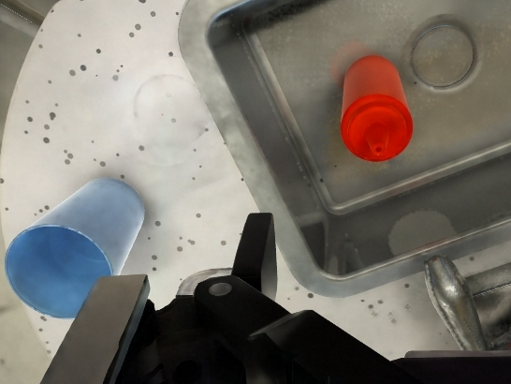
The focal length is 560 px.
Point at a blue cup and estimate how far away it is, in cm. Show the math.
Pixel: (93, 228)
Edges: (21, 300), (135, 190)
Apparent span = √((135 − 21)² + (300 − 190)²) = 158 px
True span ≈ 7.5 cm
Distance = focal length × true span / apparent span = 560 × 7.5 / 158 = 26.6 cm
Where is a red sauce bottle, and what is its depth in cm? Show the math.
Pixel: (371, 80)
Edges: (341, 108), (408, 108)
Apparent span = 408 − 341 = 67 px
True span ≈ 3.3 cm
Distance = focal length × true span / apparent span = 560 × 3.3 / 67 = 27.6 cm
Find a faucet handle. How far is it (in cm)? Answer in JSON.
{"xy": [459, 299], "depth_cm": 28.1}
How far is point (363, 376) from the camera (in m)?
0.080
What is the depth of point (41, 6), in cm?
82.5
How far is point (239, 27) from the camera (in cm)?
32.9
